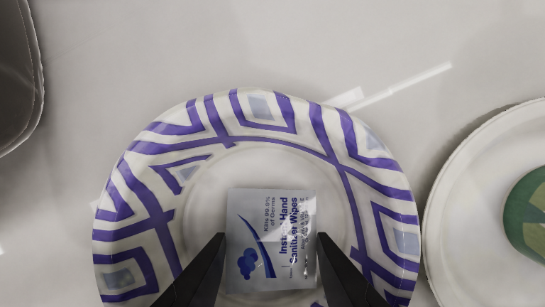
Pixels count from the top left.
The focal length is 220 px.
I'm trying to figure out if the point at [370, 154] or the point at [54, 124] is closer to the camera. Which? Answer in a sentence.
The point at [370, 154] is closer to the camera.

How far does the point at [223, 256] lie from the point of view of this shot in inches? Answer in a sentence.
It's about 4.3 inches away.

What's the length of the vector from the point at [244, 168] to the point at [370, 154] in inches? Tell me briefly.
Close to 2.7 inches.

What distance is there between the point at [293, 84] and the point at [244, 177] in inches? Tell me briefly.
Around 2.4 inches, point to point.

